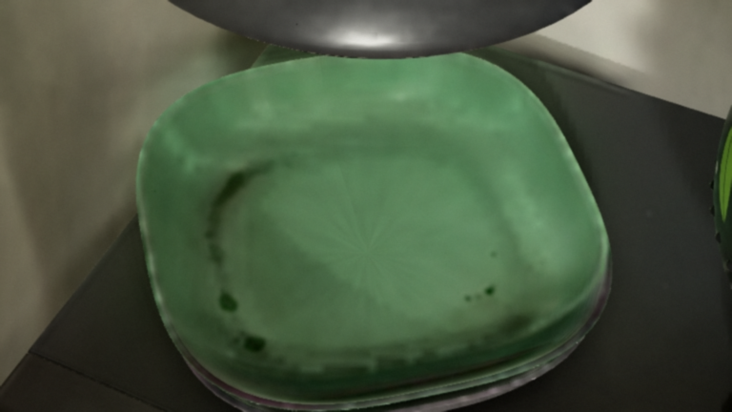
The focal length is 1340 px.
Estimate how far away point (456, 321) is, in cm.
39.7
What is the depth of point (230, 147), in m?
0.434
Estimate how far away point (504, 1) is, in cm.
25.3
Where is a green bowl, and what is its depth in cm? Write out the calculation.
Position in the image: (383, 245)
Edges: (147, 270), (586, 182)
Apparent size = √((586 - 147)² + (270 - 182)²) = 448 px
Actual size ≈ 13.5 cm
Distance from the camera = focal length × actual size / apparent size = 1340 × 13.5 / 448 = 40.4 cm
